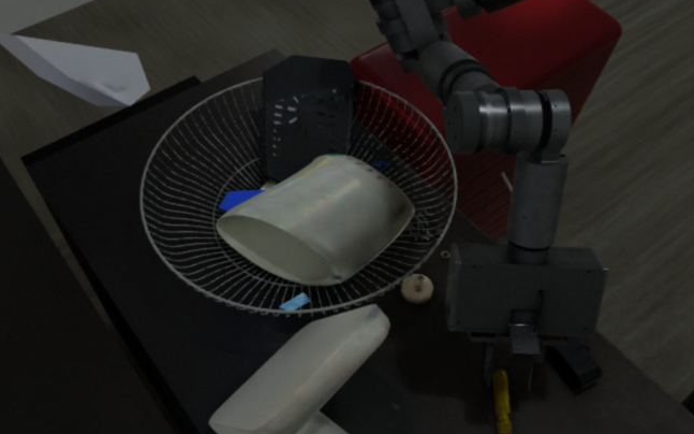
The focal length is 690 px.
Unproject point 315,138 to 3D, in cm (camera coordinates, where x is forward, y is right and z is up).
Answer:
(100.8, -4.6, 11.6)

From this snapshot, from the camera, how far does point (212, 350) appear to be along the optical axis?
0.852 m

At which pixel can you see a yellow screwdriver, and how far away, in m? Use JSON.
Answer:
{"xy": [503, 411], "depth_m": 0.787}

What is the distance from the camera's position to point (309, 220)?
859 mm

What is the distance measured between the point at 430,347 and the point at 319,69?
1.464 feet

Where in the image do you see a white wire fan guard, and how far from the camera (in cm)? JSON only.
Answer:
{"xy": [142, 194], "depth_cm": 89.3}

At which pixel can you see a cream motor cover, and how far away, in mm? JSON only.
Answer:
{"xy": [310, 228], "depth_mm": 854}

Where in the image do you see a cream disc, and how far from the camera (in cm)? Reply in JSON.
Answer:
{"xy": [411, 289], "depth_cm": 89.2}

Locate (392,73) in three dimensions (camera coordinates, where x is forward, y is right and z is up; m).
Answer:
(1.254, 0.082, 0.260)

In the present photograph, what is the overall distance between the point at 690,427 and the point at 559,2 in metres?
0.896

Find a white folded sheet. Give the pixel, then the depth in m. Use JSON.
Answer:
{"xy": [88, 76], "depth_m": 1.273}

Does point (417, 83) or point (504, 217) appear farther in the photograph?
point (504, 217)

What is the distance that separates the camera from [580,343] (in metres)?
0.824

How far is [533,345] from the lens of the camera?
2.292 feet

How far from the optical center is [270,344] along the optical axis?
85.7 centimetres

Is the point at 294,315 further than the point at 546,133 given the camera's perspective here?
Yes

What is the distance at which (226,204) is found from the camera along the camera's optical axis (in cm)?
96.0

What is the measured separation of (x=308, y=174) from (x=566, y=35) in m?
0.697

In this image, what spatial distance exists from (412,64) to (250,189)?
30.2cm

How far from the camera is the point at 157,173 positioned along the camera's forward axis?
40.91 inches

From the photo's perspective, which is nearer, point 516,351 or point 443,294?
point 516,351

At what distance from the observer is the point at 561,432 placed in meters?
0.787
